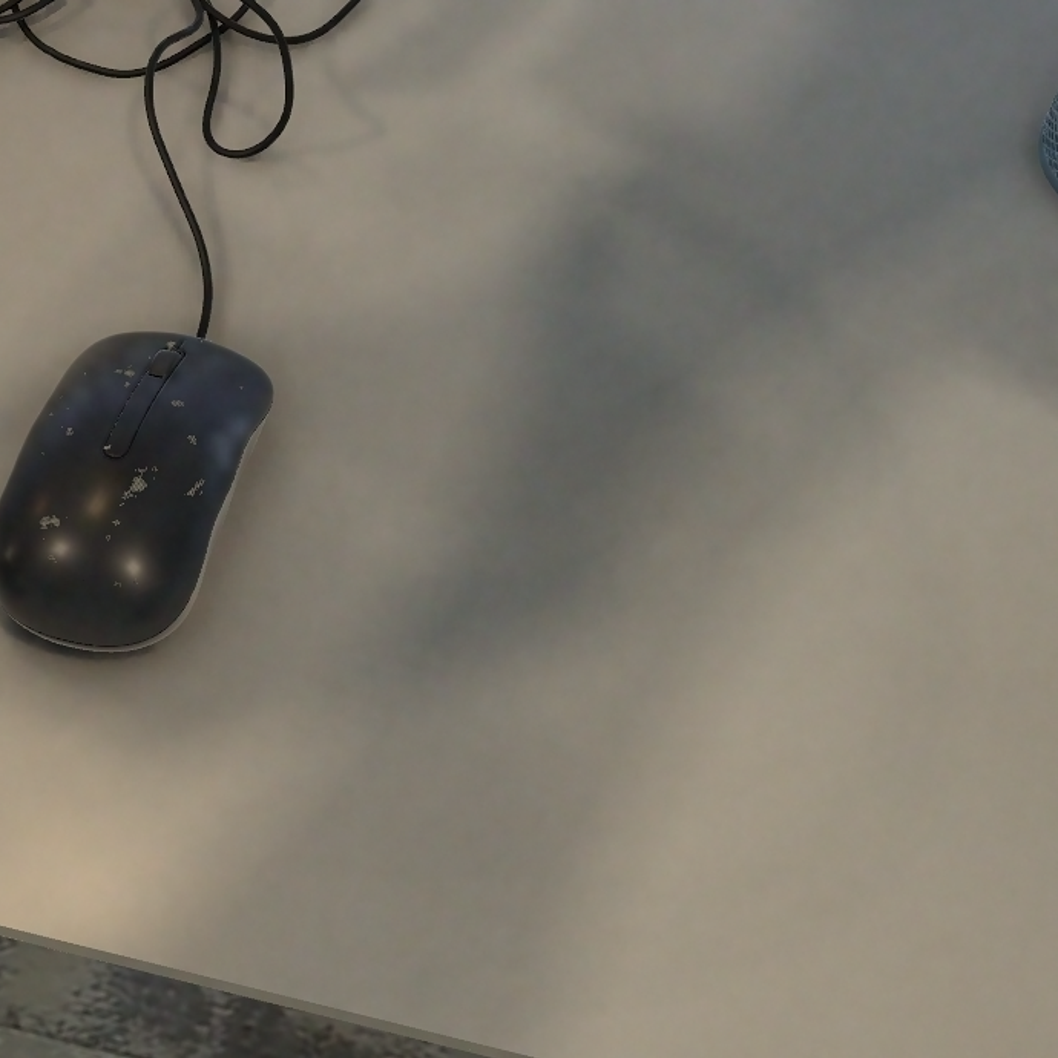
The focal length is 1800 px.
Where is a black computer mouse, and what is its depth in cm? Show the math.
Pixel: (160, 491)
Edge pixels: (20, 447), (222, 526)
Span in the image = sqrt((222 - 20)**2 + (526 - 447)**2) = 217 px
Actual span ~ 6.2 cm
Depth = focal length * actual span / span in the image = 1800 * 6.2 / 217 = 51.4 cm
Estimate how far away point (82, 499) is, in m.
0.500
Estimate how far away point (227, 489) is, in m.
0.517
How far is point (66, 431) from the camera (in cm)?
51.5
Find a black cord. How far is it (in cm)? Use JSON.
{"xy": [233, 20], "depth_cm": 66.0}
